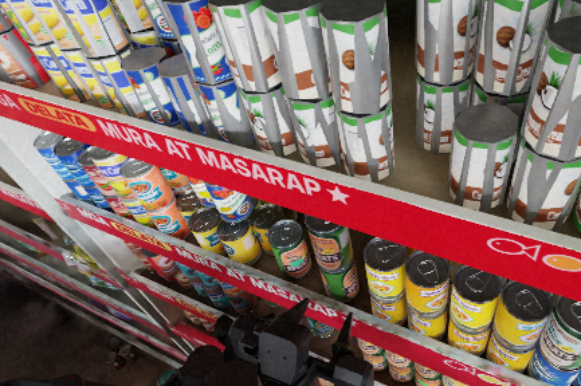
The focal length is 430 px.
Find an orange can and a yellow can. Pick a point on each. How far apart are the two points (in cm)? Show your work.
Orange can: pixel (138, 180), depth ~ 66.5 cm
Yellow can: pixel (432, 290), depth ~ 49.5 cm
Offset in the image plane ~ 44.0 cm
Depth offset = 66.5 - 49.5 = 17.0 cm
Total distance = sqrt(offset in the image plane**2 + depth offset**2) = sqrt(44.0**2 + 17.0**2) = 47.2 cm
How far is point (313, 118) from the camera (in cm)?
41.2
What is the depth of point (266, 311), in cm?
96.9
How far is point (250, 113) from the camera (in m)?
0.442
